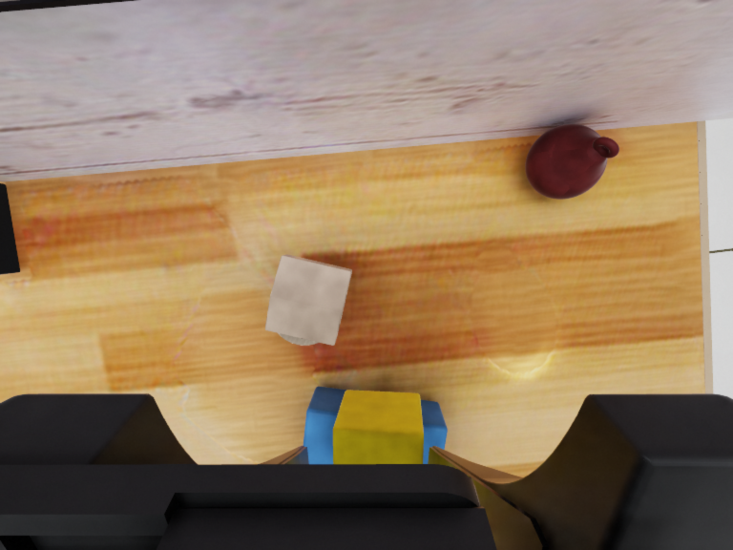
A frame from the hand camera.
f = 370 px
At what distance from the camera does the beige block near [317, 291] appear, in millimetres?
147mm

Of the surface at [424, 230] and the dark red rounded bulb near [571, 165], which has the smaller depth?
the dark red rounded bulb near [571, 165]

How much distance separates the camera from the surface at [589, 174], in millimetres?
149mm

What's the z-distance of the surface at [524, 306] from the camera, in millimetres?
189mm

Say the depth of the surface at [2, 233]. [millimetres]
178mm

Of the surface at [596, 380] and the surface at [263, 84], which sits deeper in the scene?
the surface at [596, 380]

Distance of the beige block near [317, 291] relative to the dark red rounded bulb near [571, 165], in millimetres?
114mm

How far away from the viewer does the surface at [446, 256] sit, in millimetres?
186mm

